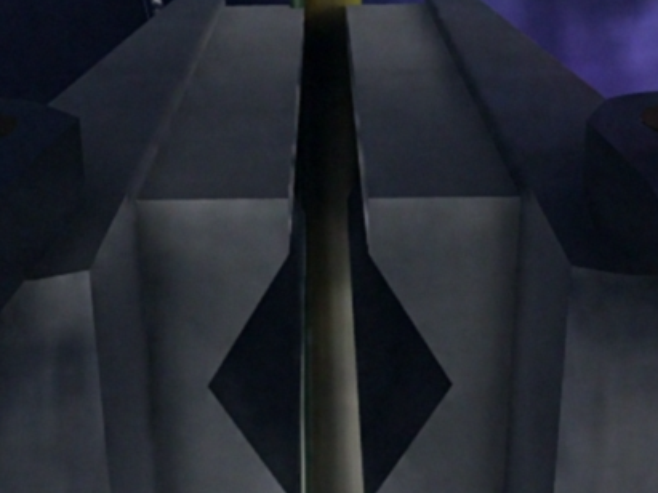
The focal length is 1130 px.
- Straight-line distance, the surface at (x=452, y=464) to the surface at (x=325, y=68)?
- Approximately 0.06 metres.
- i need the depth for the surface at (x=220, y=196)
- Approximately 0.06 metres.
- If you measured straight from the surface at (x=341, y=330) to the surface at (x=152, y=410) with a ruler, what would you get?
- Approximately 0.05 metres.
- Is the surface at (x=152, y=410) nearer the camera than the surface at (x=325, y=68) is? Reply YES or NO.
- YES.
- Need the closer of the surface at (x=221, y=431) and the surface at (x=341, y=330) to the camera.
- The surface at (x=221, y=431).
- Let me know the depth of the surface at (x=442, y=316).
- Approximately 0.06 metres.
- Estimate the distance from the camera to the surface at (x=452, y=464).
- Approximately 0.06 metres.
